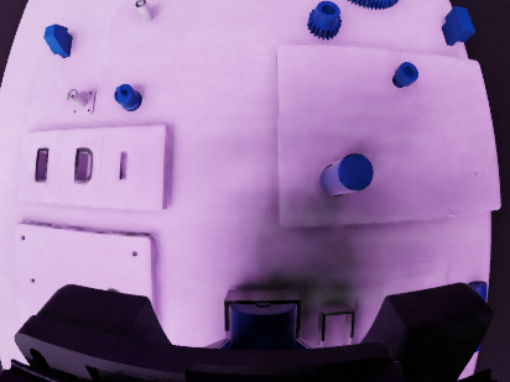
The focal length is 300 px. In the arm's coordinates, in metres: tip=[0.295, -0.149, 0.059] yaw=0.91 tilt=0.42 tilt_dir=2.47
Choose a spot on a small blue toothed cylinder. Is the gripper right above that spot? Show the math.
Small blue toothed cylinder: at (331, 22)
Where the gripper would land: (261, 333)
Gap right in the picture ≈ 0.045 m
Gap up in the picture ≈ 0.185 m
Picture right, in the arm's axes = (cos(yaw), sin(yaw)) = (cos(0.91), sin(0.91)) = (0.614, 0.790)
Picture up, in the arm's axes = (-sin(yaw), cos(yaw)) = (-0.790, 0.614)
Move = gap right · picture right + gap up · picture up = 0.045 · (0.614, 0.790) + 0.185 · (-0.790, 0.614) = (-0.119, 0.149) m
New position = tip + move = (0.295, -0.149) + (-0.119, 0.149) = (0.176, 0.000) m
Length of the move = √((-0.119)² + 0.149²) = 0.191 m
Lined up (within 0.02 m)? 0.191 ≥ 0.02, so no
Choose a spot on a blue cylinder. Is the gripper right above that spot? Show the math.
Blue cylinder: at (355, 169)
Where the gripper would land: (261, 333)
Gap right in the picture ≈ 0.040 m
Gap up in the picture ≈ 0.089 m
Picture right, in the arm's axes = (cos(yaw), sin(yaw)) = (cos(0.91), sin(0.91)) = (0.614, 0.790)
Picture up, in the arm's axes = (-sin(yaw), cos(yaw)) = (-0.790, 0.614)
Move = gap right · picture right + gap up · picture up = 0.040 · (0.614, 0.790) + 0.089 · (-0.790, 0.614) = (-0.046, 0.086) m
New position = tip + move = (0.295, -0.149) + (-0.046, 0.086) = (0.249, -0.063) m
Length of the move = √((-0.046)² + 0.086²) = 0.098 m
Lined up (within 0.02 m)? 0.098 ≥ 0.02, so no
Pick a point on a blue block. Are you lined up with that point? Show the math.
Blue block: at (454, 29)
Where the gripper would land: (261, 333)
Gap right in the picture ≈ 0.141 m
Gap up in the picture ≈ 0.190 m
Picture right, in the arm's axes = (cos(yaw), sin(yaw)) = (cos(0.91), sin(0.91)) = (0.614, 0.790)
Picture up, in the arm's axes = (-sin(yaw), cos(yaw)) = (-0.790, 0.614)
Move = gap right · picture right + gap up · picture up = 0.141 · (0.614, 0.790) + 0.190 · (-0.790, 0.614) = (-0.064, 0.228) m
New position = tip + move = (0.295, -0.149) + (-0.064, 0.228) = (0.231, 0.079) m
Length of the move = √((-0.064)² + 0.228²) = 0.237 m
Lined up (within 0.02 m)? 0.237 ≥ 0.02, so no
